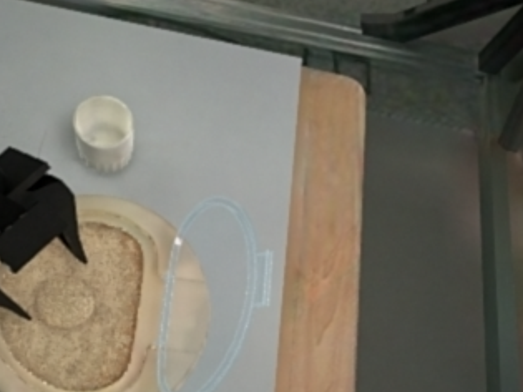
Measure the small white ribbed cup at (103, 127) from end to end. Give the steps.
Real size ≈ 8.5 cm
Opposite edges: (103, 95), (103, 172)
Apparent size = 172 - 95 = 77 px
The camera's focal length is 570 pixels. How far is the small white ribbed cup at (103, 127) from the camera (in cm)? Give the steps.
Distance = focal length · real size / apparent size = 570 · 8.5 / 77 = 62.9 cm
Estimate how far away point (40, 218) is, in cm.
34.1
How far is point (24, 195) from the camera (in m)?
0.40
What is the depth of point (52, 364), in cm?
47.8
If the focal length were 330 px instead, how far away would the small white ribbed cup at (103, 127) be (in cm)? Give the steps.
Distance = focal length · real size / apparent size = 330 · 8.5 / 77 = 36.4 cm
